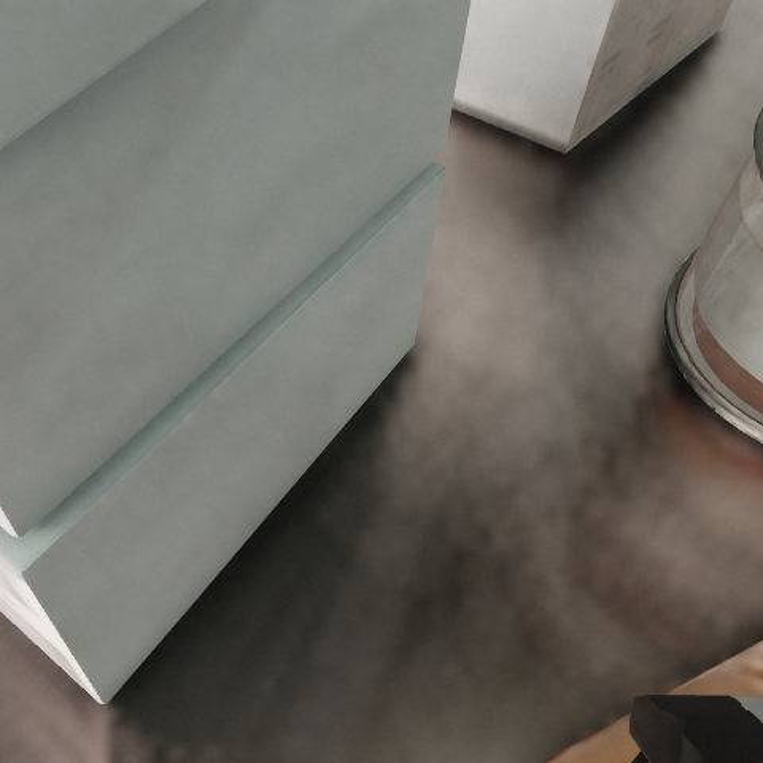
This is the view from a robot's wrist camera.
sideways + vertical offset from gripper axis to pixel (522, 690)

Right: 5.0 centimetres and down: 3.4 centimetres

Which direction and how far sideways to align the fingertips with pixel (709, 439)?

Right: 11.8 centimetres

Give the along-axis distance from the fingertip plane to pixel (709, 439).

12.5 centimetres

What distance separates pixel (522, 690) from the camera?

16.1 centimetres

